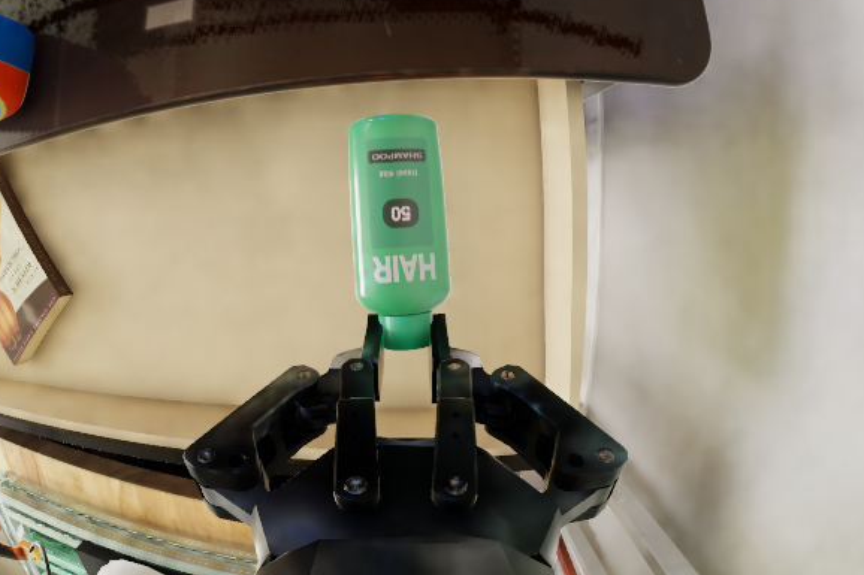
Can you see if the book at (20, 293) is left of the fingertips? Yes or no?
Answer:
yes
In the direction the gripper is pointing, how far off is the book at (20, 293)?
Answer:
12.5 cm
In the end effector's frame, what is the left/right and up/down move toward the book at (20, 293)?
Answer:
40.3 cm to the left, 5.4 cm down
